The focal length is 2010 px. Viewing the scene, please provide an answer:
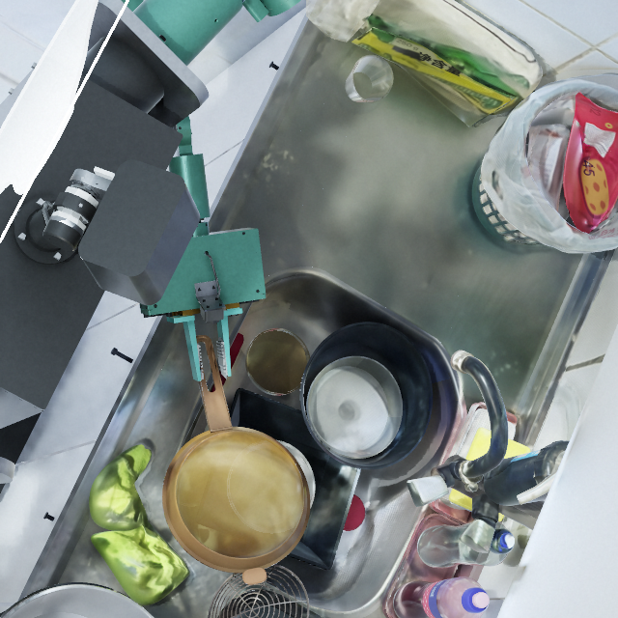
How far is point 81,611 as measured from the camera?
2444mm

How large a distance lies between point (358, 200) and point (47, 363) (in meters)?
0.847

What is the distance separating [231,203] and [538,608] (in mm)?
954

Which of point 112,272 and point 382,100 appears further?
point 382,100

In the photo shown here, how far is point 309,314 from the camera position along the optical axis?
9.163 ft

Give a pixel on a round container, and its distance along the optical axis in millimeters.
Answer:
[351, 386], 2752 millimeters

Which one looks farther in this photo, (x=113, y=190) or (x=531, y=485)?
(x=531, y=485)

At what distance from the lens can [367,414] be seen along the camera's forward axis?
2.754 meters

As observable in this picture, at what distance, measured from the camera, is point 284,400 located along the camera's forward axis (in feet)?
9.123

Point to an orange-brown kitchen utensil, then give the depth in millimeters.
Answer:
[226,499], 2368 millimeters

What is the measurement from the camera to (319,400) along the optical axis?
273.2cm

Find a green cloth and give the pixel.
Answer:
(146,579)

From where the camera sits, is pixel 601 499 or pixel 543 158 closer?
pixel 601 499

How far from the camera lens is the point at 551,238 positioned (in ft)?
8.509

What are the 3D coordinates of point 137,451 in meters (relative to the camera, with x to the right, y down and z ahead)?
(-0.217, 0.181, 2.546)

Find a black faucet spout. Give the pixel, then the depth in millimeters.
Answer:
(467, 364), 2343 millimeters

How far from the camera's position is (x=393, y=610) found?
2.652 meters

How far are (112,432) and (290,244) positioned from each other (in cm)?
35.4

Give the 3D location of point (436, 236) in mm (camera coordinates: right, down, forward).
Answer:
(176, -100, 2755)

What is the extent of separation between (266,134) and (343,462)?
0.448 m

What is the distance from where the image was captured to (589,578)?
1789 mm
